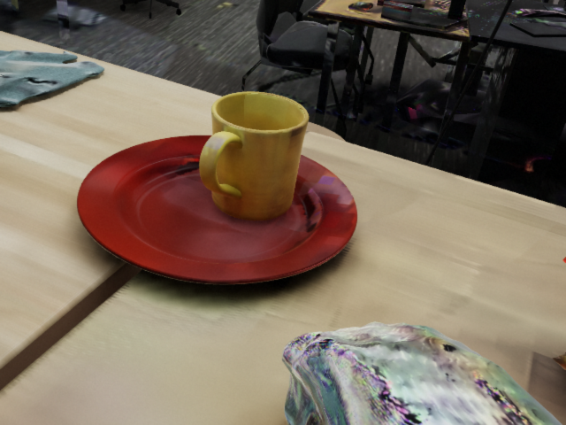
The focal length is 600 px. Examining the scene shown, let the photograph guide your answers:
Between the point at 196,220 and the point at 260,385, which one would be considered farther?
the point at 196,220

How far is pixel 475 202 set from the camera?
0.674 meters

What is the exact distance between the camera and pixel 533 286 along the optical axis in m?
0.552

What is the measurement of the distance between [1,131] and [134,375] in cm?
40.1

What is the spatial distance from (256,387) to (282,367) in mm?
27

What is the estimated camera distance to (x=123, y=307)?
467mm

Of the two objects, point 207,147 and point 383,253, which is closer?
point 207,147

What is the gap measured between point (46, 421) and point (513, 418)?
273 mm

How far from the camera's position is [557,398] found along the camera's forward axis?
43.8 centimetres

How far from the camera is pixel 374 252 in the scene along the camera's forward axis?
0.568 metres

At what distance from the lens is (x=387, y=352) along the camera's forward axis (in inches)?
12.25

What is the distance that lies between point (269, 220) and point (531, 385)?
0.882 ft

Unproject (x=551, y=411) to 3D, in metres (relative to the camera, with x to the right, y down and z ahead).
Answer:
(0.191, 0.141, 0.428)

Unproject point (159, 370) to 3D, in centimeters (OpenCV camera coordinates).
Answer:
(-8.6, 11.0, 41.8)

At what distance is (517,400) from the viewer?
0.944ft

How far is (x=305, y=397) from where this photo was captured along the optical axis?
34.6cm
